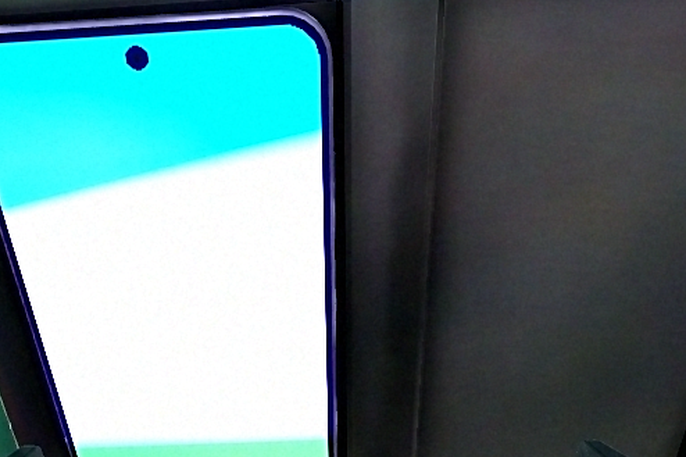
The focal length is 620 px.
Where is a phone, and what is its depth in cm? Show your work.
Position in the image: (182, 310)
Opposite edges: (19, 293), (335, 284)
Span in pixels = √((335 - 19)² + (293 - 284)²) = 316 px
Actual span ≈ 7.5 cm
Distance = focal length × actual span / span in pixels = 620 × 7.5 / 316 = 14.7 cm
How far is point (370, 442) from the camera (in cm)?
17.2
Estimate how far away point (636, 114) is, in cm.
13.6
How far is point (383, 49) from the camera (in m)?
0.122
